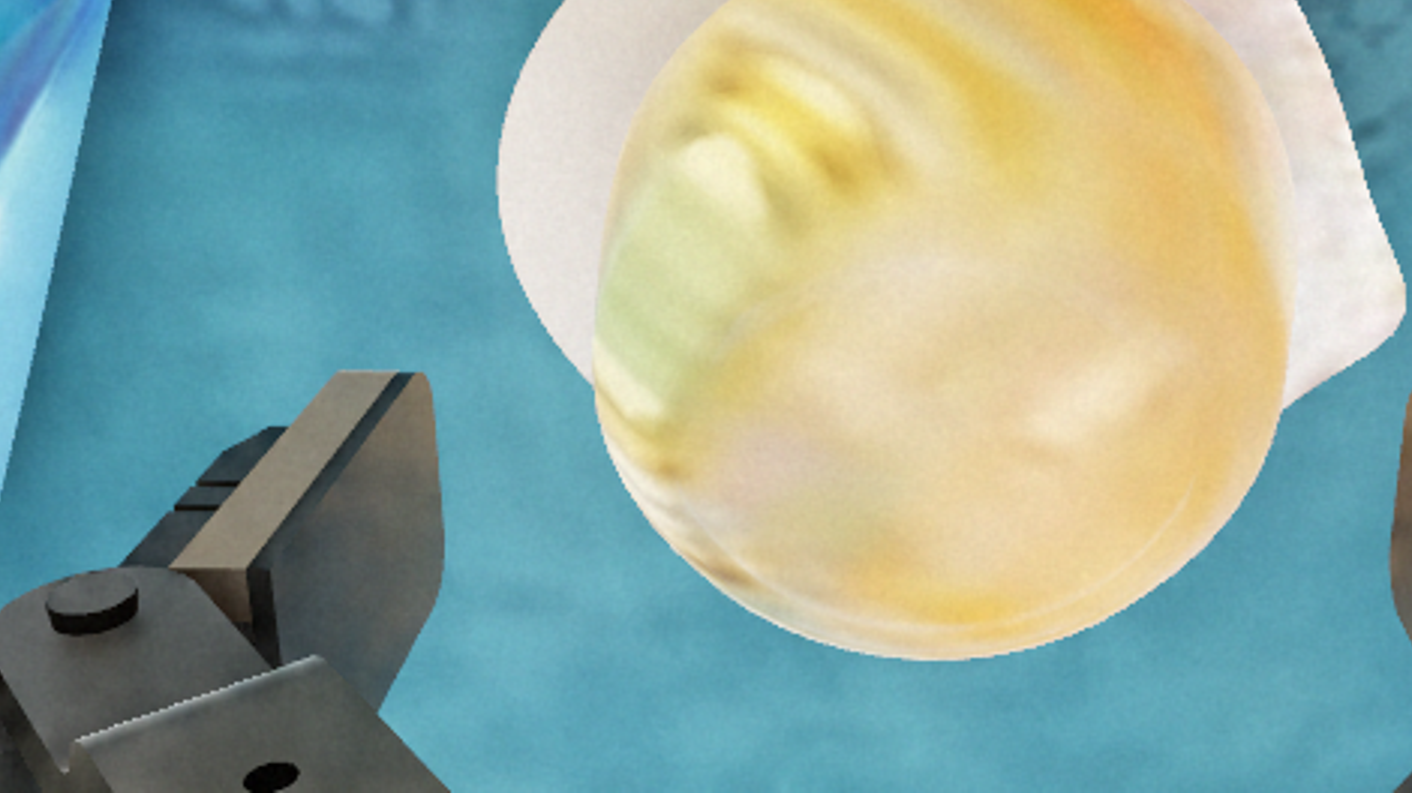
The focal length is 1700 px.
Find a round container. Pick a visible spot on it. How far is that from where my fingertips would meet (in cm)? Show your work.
Where the fingertips would meet: pixel (921, 448), depth ≈ 15.6 cm
Round container: pixel (893, 334), depth ≈ 14.8 cm
Forward = object depth − fingertip depth = 14.8 − 15.6 = -0.8 cm
Right of the fingertips ≈ -0.2 cm
Down from the fingertips ≈ -1.1 cm
Total distance = √(forward² + right² + down²) = √((-0.8)² + (-0.2)² + (-1.1)²) = 1.4 cm
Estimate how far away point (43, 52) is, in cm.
16.6
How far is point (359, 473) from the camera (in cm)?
12.8
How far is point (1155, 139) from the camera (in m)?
0.151
